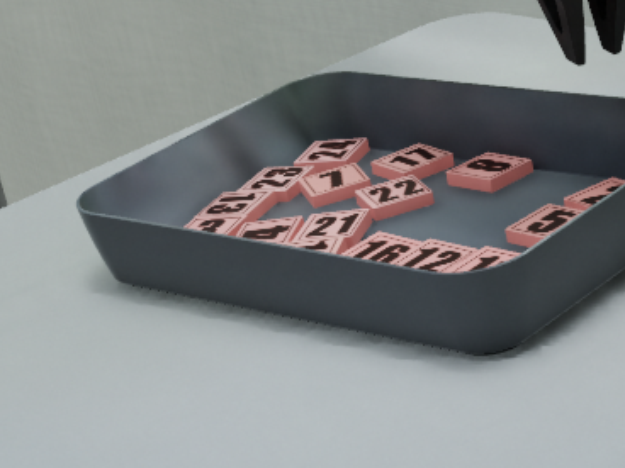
estimated depth of the number tile at (228, 207): 1046 millimeters
depth of point (525, 136): 1028 millimeters
3D dist the number tile at (228, 207) to point (24, 368): 147 millimeters
point (24, 368) depth value: 950 millimeters
lens-to-point (372, 409) distance: 841 millimeters
